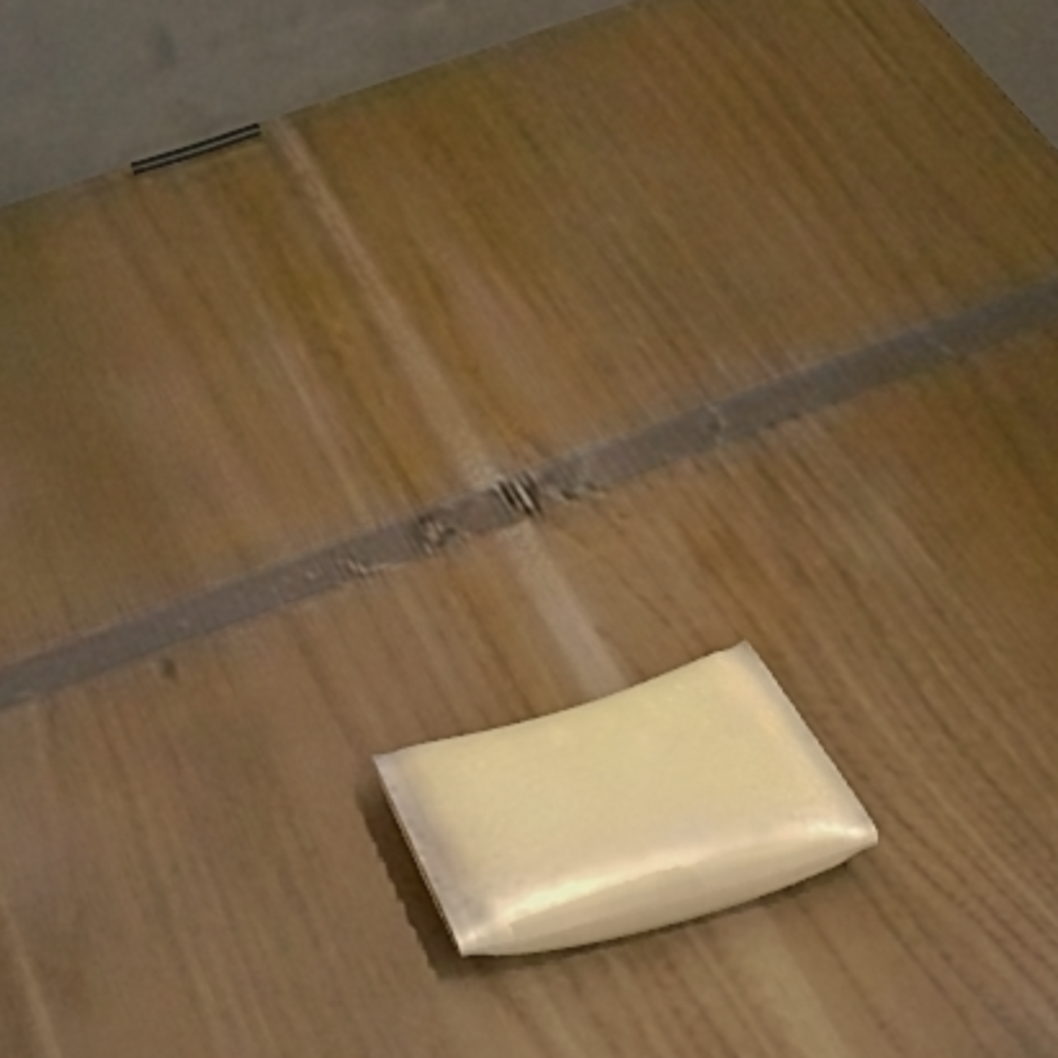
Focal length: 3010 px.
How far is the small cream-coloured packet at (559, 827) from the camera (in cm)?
76.7
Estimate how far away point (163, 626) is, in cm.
86.5
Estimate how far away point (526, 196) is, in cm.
99.1
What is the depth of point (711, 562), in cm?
85.8
